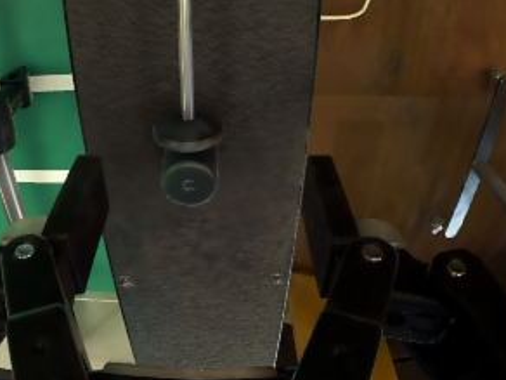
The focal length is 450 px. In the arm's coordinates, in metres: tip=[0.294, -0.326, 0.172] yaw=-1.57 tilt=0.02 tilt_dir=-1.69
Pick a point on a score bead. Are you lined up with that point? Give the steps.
Score bead: at (208, 136)
Spot straight below the gripper: (206, 72)
Error right in the image ≈ 0.001 m
Error up in the image ≈ -0.016 m
Image right, in the arm's axes = (cos(yaw), sin(yaw)) = (cos(-1.57), sin(-1.57)) = (0.001, -1.000)
Image up, in the arm's axes = (-sin(yaw), cos(yaw)) = (1.000, 0.001)
Move = error right · image right + error up · image up = 0.001 · (0.001, -1.000) + (-0.016) · (1.000, 0.001) = (-0.016, -0.001) m
Goal = tip + move = (0.294, -0.326) + (-0.016, -0.001) = (0.278, -0.327) m
Length of the move = √((-0.016)² + (-0.001)²) = 0.016 m
Lined up (within 0.02 m)? 0.016 < 0.02, so yes
